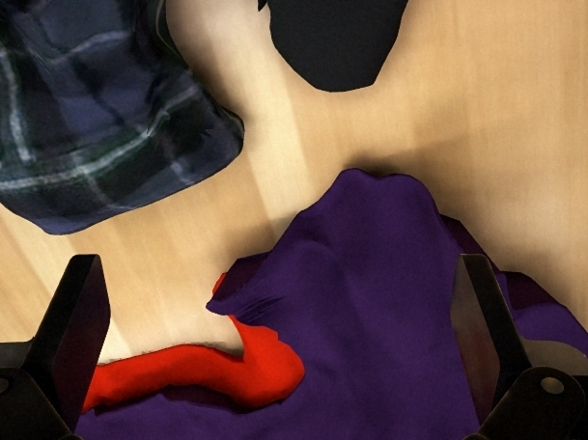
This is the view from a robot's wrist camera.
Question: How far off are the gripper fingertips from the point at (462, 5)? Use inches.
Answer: The gap is 6.3 in.

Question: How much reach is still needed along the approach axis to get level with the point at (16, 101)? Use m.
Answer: Close to 0.093 m.

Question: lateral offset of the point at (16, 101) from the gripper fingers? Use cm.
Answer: My estimate is 10.1 cm to the left.

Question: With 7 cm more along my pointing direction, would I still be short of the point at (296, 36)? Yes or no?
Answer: yes

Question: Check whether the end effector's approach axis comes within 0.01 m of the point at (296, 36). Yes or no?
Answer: no

